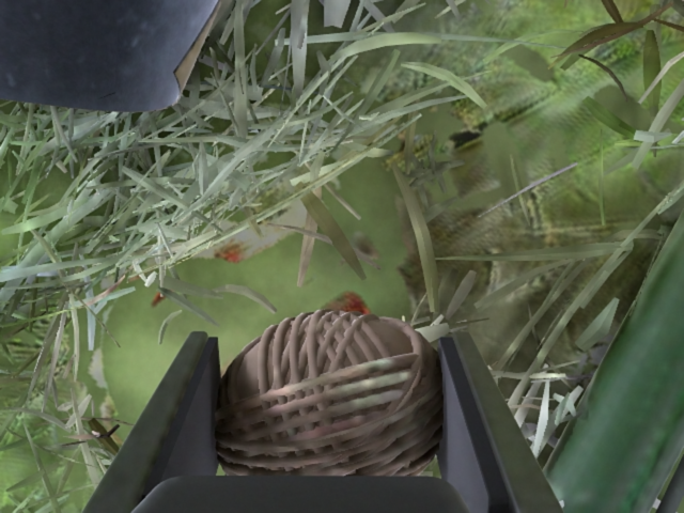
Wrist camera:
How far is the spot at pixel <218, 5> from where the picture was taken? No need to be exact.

Depth: 17 cm.

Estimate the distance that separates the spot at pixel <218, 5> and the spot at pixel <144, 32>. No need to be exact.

That's roughly 5 cm.

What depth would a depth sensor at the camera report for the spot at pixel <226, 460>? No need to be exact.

14 cm from the camera.

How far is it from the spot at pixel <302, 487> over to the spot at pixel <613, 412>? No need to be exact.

It's about 17 cm.

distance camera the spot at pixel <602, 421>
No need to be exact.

19 cm, roughly.

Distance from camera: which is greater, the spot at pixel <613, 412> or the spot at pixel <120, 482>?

The spot at pixel <613, 412>, it's more distant.

